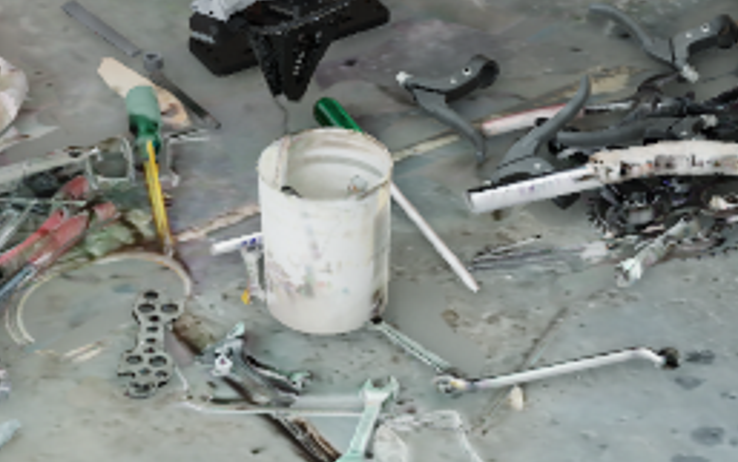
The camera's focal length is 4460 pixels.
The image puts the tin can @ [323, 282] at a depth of four hundred one centimetres.
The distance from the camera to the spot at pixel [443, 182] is four hundred twenty-five centimetres.
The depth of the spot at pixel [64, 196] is four hundred twenty-two centimetres.
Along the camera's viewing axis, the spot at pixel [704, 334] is four hundred four centimetres out.
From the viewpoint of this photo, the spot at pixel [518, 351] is four hundred two centimetres away.
